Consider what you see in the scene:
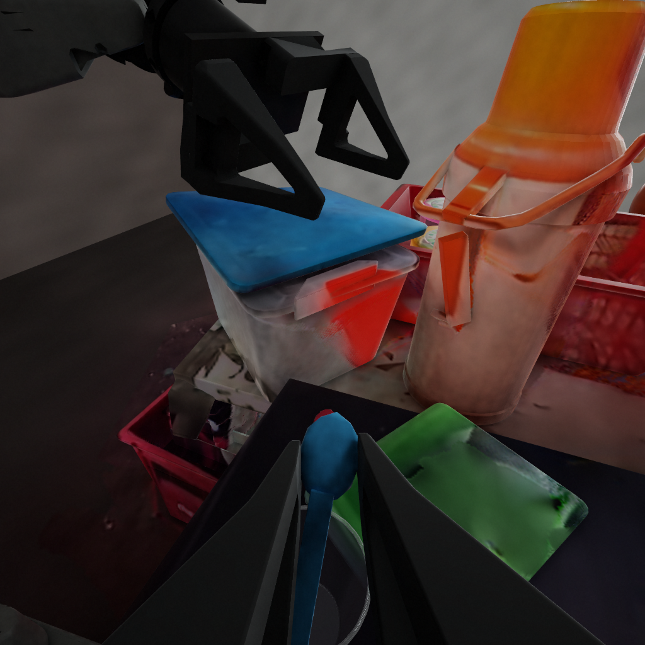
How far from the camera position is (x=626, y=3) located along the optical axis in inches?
8.36

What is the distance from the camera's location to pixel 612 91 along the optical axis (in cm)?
23.4

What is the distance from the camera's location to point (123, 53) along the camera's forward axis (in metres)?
0.25

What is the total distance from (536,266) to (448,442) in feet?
0.55

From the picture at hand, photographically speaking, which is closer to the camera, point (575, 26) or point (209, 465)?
point (575, 26)

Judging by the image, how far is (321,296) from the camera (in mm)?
330

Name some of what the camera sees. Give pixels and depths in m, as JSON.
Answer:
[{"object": "orange jug", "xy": [559, 202], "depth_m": 0.226}, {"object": "blue plastic spoon", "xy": [332, 432], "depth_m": 0.107}]

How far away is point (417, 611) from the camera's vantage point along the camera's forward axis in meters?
0.05

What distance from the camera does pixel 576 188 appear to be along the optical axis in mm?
228

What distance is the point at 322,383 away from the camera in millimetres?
449

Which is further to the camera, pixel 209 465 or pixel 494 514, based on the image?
pixel 209 465

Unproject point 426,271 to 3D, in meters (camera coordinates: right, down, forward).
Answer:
(0.142, -0.069, 0.482)

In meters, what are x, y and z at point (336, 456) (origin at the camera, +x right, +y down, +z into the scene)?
(0.004, 0.040, 0.106)

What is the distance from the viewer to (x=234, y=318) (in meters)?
0.42

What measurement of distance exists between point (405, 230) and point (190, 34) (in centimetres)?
28.2

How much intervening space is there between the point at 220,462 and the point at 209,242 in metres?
0.66

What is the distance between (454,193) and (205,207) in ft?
0.91

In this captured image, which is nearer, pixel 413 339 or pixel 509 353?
pixel 509 353
